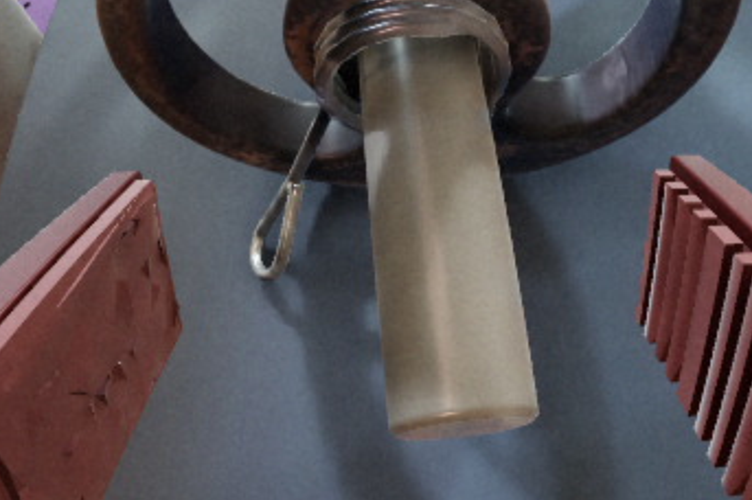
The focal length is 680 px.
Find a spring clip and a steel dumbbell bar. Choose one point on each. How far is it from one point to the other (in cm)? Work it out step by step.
Spring clip: pixel (371, 18), depth ≈ 12.8 cm
Steel dumbbell bar: pixel (454, 349), depth ≈ 10.9 cm
Gap across the image ≈ 6.3 cm
Depth gap = 12.8 − 10.9 = 1.9 cm
Straight-line distance = √(gap across the image² + depth gap²) = √(6.3² + 1.9²) = 6.6 cm
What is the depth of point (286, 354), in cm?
19.9
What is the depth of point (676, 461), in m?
0.185
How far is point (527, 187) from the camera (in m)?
0.221
